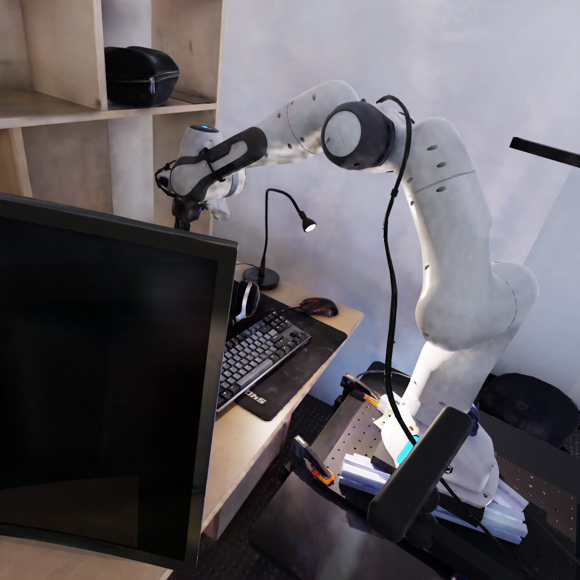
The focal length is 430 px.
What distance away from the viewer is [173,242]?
0.35 m

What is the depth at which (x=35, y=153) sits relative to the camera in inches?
41.77

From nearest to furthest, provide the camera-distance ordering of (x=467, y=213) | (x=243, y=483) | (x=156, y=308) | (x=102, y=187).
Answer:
1. (x=156, y=308)
2. (x=467, y=213)
3. (x=102, y=187)
4. (x=243, y=483)

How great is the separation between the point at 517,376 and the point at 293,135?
175.0cm

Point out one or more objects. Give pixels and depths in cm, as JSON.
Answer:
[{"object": "black zippered case", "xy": [141, 70], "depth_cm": 92.6}, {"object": "black gooseneck stand", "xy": [269, 283], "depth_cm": 133.2}]

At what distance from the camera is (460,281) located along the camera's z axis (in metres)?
0.60

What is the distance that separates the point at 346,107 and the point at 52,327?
508mm

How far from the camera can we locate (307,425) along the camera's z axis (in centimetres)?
185.1

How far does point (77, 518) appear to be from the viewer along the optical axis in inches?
19.81

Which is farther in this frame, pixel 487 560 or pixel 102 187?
pixel 102 187

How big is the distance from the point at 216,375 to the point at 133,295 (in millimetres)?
104

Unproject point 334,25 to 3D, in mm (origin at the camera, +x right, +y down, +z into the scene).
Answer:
(139, -827, 1333)

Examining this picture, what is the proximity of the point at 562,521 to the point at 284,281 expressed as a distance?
92.7cm

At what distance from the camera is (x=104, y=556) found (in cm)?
62.9

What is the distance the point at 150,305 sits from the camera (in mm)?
376

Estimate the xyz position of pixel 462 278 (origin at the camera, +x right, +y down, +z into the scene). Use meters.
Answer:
(0.242, -0.015, 0.598)

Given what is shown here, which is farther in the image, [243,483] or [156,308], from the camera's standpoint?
[243,483]

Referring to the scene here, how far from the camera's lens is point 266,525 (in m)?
0.73
